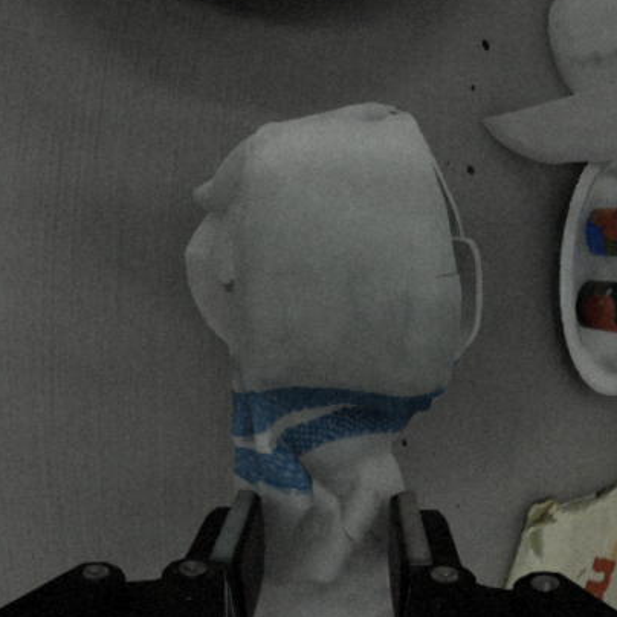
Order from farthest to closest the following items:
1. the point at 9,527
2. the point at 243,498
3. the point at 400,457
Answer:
the point at 400,457, the point at 9,527, the point at 243,498

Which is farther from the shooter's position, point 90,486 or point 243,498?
point 90,486

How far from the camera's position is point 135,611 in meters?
0.097

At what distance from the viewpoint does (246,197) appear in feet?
0.415

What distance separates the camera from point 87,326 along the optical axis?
25.8 centimetres

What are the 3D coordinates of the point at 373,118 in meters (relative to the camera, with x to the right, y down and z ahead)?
(0.015, -0.045, 0.130)

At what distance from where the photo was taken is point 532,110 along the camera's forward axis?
320 mm

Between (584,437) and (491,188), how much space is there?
253 millimetres

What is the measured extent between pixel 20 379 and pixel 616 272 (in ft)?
1.507

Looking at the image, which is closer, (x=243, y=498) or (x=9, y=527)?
(x=243, y=498)

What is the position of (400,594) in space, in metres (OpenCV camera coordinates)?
(0.018, 0.061, 0.110)

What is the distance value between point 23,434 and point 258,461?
0.167 metres

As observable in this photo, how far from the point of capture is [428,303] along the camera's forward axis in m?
0.113

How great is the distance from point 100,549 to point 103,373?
0.097 meters

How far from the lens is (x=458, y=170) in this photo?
1.154ft

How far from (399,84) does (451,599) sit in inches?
11.65

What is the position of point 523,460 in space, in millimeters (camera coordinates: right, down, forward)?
(166, 125, 424)

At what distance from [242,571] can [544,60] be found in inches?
16.20

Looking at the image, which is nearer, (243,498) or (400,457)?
(243,498)

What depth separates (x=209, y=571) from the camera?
0.342 feet

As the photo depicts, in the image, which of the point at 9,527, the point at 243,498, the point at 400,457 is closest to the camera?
the point at 243,498

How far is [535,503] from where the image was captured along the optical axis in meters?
0.442

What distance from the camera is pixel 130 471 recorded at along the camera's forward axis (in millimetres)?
277
